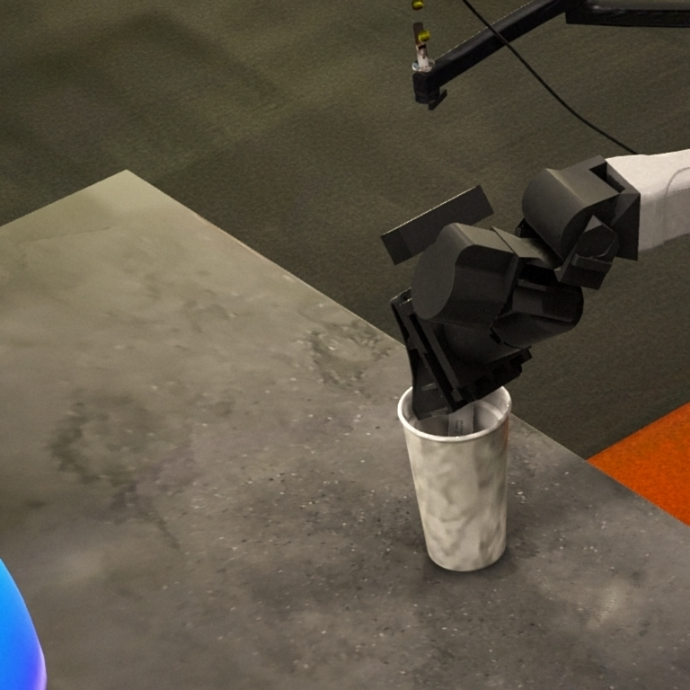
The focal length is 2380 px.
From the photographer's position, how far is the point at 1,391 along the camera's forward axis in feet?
7.372

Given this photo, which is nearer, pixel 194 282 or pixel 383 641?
pixel 383 641

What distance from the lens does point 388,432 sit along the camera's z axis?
213.4 cm

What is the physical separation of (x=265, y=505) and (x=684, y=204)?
50.6 centimetres

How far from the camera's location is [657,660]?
1.852m

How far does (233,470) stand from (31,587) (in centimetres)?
21.8

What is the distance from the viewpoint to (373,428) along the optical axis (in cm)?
214.2

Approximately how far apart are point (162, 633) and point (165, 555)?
10.1 cm

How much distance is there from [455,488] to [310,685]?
195 mm

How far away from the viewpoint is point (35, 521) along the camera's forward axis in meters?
2.075

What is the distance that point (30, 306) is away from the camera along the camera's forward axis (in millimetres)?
2366

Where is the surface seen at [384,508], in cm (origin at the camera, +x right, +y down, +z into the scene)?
(3.4, 14.0, 204.4)

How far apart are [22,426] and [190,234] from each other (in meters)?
0.348

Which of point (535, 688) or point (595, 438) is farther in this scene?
point (595, 438)

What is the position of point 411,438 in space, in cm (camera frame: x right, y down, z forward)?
(5.3, 7.5, 189.7)

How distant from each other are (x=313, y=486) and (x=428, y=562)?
152 mm

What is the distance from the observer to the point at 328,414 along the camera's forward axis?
7.105 ft

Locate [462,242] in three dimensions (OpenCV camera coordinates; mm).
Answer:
(85, -74, 1715)

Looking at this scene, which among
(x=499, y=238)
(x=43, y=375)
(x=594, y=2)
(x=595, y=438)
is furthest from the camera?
(x=595, y=438)

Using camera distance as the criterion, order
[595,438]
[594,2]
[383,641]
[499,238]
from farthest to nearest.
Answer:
[595,438], [594,2], [383,641], [499,238]

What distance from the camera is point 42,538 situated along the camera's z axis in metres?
2.053

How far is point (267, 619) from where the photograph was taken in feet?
6.354

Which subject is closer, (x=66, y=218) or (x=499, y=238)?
(x=499, y=238)
